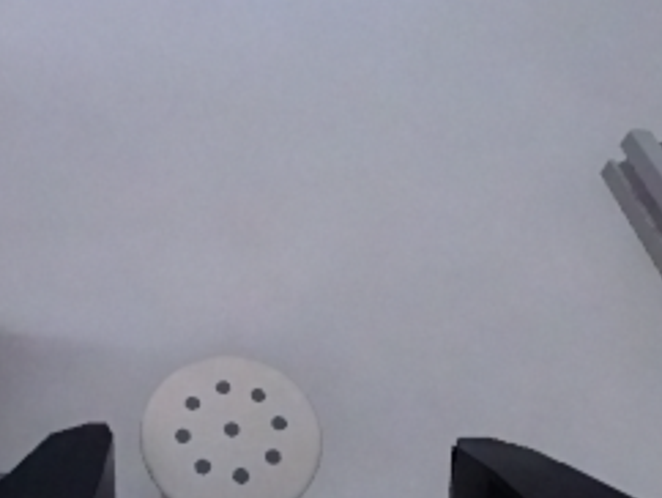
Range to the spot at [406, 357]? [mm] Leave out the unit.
171
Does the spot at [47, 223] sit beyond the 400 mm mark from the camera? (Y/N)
N
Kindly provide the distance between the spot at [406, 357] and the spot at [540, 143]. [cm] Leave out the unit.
12.9
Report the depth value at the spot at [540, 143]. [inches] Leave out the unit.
10.3
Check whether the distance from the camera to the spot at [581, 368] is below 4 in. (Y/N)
N
